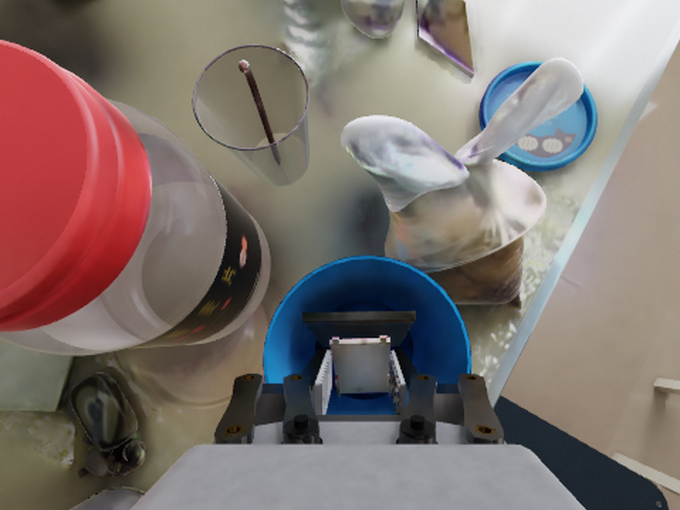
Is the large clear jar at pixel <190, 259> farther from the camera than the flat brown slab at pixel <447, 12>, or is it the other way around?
Checking the large clear jar at pixel <190, 259> against the flat brown slab at pixel <447, 12>, the farther from the camera turns out to be the flat brown slab.
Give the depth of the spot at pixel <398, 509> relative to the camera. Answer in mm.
Judging by eye, the spot at pixel <398, 509> is 59 millimetres from the camera.
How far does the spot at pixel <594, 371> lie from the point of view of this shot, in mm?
In camera coordinates, the spot at pixel <594, 371> has a depth of 970 millimetres.
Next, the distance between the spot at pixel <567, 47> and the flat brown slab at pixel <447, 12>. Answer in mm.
The vector from the spot at pixel <567, 47> to the flat brown slab at pixel <447, 12> has a length of 132 millimetres.
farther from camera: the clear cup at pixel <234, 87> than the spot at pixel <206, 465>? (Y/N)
Y.
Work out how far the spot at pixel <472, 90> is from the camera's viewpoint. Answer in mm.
The spot at pixel <472, 90> is at a depth of 362 millimetres.
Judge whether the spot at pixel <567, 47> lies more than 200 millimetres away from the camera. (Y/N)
Y.
